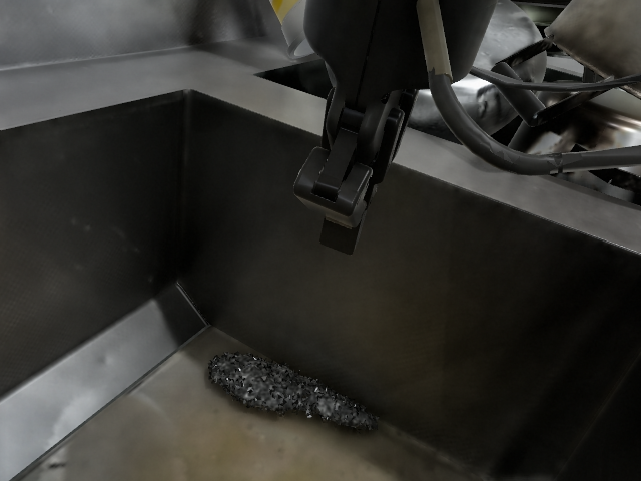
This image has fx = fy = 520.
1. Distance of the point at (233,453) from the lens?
424 mm
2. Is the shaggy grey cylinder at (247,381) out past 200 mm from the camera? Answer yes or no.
yes
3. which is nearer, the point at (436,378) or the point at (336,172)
the point at (336,172)
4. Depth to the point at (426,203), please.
378 mm
